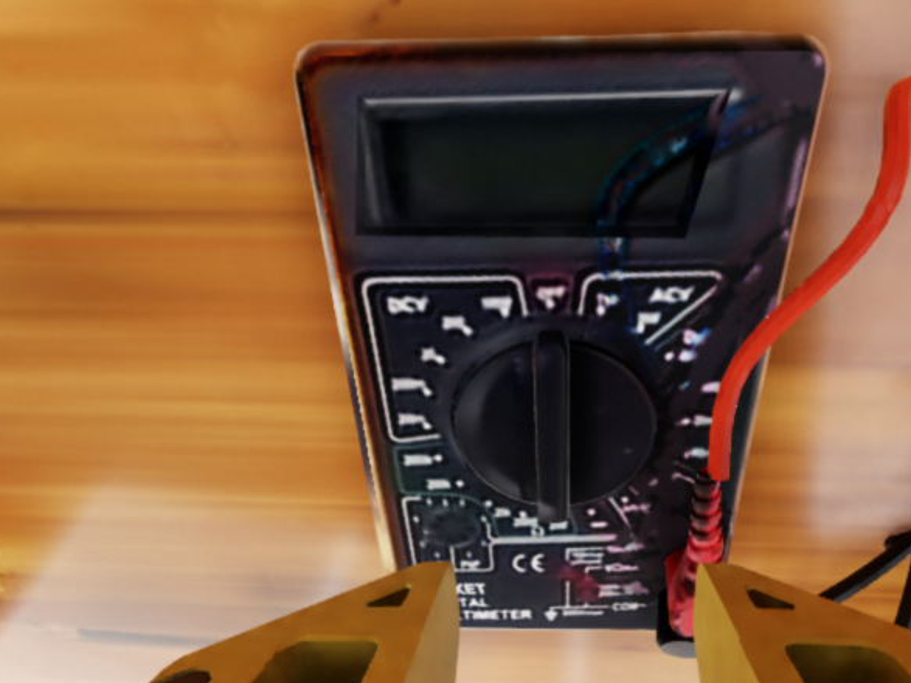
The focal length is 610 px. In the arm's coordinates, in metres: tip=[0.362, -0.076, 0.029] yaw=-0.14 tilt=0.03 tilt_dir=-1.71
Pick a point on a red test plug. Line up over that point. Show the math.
Red test plug: at (688, 558)
Going straight down, the gripper lands at: (571, 457)
Gap right in the image: about 0.021 m
Gap up in the image: about -0.016 m
Image right, in the arm's axes = (cos(yaw), sin(yaw)) = (cos(-0.14), sin(-0.14)) = (0.990, -0.140)
Image up, in the arm's axes = (-sin(yaw), cos(yaw)) = (0.140, 0.990)
Move = gap right * image right + gap up * image up = 0.021 * (0.990, -0.140) + (-0.016) * (0.140, 0.990) = (0.019, -0.019) m
Goal = tip + move = (0.362, -0.076) + (0.019, -0.019) = (0.381, -0.095) m
Distance to move = sqrt(0.019^2 + (-0.019)^2) = 0.027 m
Already lined up (within 0.02 m)? 0.027 >= 0.02, so no
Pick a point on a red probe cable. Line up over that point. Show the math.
Red probe cable: at (829, 273)
Going straight down, the gripper lands at: (571, 457)
Gap right in the image: about 0.038 m
Gap up in the image: about 0.039 m
Image right, in the arm's axes = (cos(yaw), sin(yaw)) = (cos(-0.14), sin(-0.14)) = (0.990, -0.140)
Image up, in the arm's axes = (-sin(yaw), cos(yaw)) = (0.140, 0.990)
Move = gap right * image right + gap up * image up = 0.038 * (0.990, -0.140) + 0.039 * (0.140, 0.990) = (0.043, 0.033) m
Goal = tip + move = (0.362, -0.076) + (0.043, 0.033) = (0.405, -0.043) m
Distance to move = sqrt(0.043^2 + 0.033^2) = 0.054 m
Already lined up (within 0.02 m)? 0.054 >= 0.02, so no
